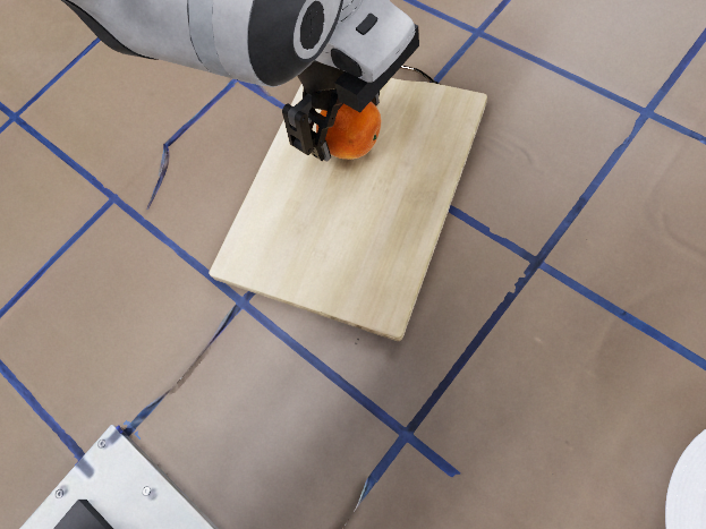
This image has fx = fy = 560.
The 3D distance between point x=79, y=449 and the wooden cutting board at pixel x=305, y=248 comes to 0.33 m.
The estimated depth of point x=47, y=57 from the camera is 0.86 m.
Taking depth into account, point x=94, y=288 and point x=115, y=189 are 0.14 m apart.
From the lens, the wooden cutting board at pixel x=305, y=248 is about 0.65 m away.
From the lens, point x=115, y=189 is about 0.74 m away.
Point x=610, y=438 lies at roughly 0.54 m from the camera.
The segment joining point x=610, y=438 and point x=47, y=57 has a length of 0.92 m.
